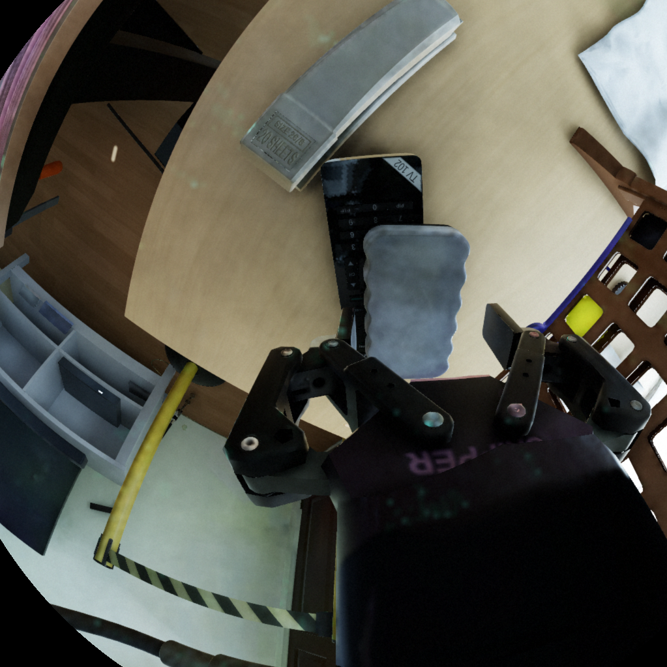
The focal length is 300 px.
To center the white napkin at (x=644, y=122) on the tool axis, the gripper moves 0.18m right and 0.15m up.
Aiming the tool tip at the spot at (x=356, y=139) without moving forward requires 0.04m left and 0.10m up.
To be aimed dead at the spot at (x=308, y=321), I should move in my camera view down.
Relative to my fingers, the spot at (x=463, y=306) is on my right.
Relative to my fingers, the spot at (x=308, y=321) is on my left.
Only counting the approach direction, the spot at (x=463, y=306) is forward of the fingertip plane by 0.05m.
